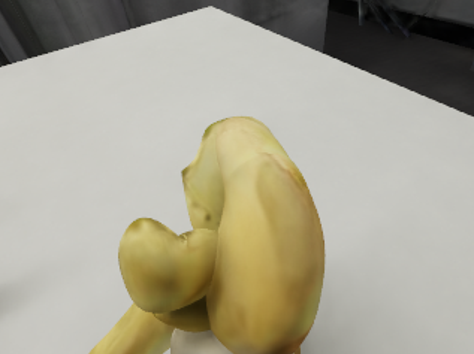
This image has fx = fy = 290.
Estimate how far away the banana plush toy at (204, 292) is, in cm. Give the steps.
Physical span ≈ 5.8 cm
Edges: (118, 264), (310, 327)
Apparent span = √((310 - 118)² + (327 - 264)²) = 202 px
Distance = focal length · physical span / apparent span = 290 · 5.8 / 202 = 8.3 cm
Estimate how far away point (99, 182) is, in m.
0.268
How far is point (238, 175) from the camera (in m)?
0.096
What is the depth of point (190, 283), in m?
0.080
